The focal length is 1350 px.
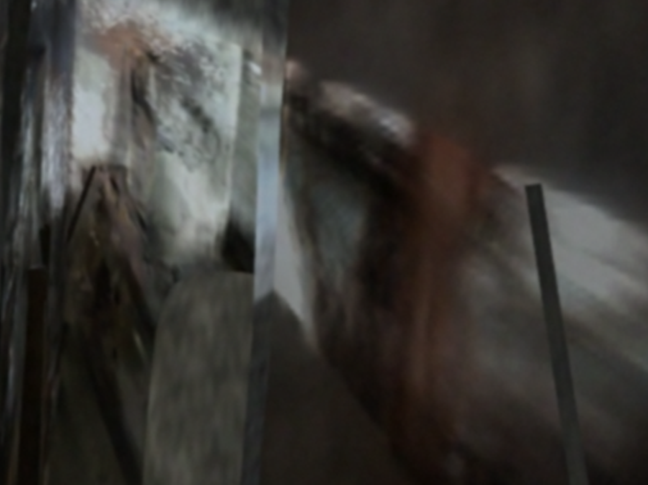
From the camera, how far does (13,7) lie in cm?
195.4

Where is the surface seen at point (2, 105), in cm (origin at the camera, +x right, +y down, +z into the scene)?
(-47.4, -20.2, 197.1)

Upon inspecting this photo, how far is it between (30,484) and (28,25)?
748mm

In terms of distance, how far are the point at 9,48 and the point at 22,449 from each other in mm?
653

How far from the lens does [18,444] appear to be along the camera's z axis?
7.099ft

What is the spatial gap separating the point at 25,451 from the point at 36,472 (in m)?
0.047

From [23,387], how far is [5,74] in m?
0.514

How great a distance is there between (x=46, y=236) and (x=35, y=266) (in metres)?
0.055

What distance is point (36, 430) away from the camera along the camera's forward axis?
7.166 feet

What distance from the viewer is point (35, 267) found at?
2.132 metres

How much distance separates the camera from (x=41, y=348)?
2.163m

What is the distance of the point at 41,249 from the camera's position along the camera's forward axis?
2173 mm

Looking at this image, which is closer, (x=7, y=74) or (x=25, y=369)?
(x=7, y=74)

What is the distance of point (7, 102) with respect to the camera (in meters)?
1.969

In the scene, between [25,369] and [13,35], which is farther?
[25,369]

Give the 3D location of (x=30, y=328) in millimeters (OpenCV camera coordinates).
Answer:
(-465, 137, 2141)

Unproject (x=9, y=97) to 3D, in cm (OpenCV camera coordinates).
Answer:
(-46.4, -21.4, 196.9)

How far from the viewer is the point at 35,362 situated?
7.083 ft

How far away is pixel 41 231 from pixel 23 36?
1.139ft

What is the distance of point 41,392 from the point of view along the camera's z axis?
2.179 metres

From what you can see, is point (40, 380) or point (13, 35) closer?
point (13, 35)
